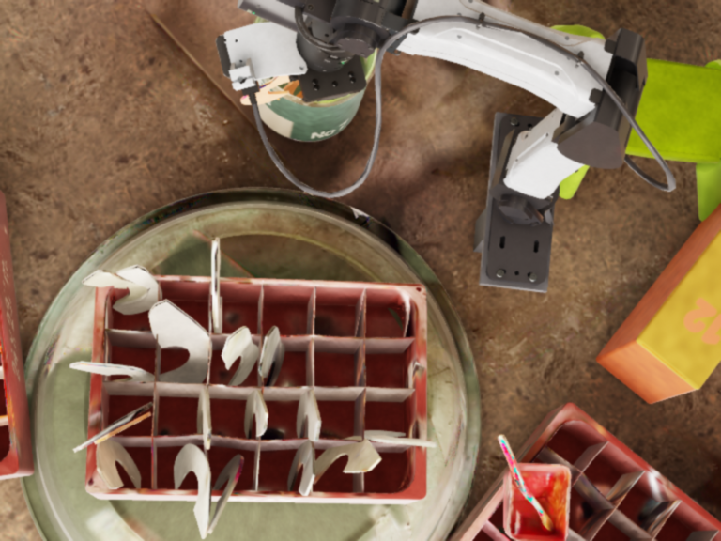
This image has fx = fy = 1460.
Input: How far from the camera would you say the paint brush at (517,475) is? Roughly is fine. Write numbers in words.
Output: One hundred seventy-three centimetres
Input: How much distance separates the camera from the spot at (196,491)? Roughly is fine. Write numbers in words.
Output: One hundred fifty-seven centimetres
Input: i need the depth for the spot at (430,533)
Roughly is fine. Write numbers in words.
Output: One hundred eighty-two centimetres
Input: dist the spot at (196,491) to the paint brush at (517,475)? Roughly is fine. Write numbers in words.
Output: Forty centimetres
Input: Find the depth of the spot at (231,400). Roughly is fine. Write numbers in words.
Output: One hundred seventy centimetres
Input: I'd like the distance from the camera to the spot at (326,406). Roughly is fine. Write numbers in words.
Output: One hundred seventy-one centimetres
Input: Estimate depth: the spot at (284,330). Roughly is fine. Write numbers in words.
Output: One hundred seventy-three centimetres
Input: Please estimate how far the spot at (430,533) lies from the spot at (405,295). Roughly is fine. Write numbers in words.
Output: Thirty-four centimetres
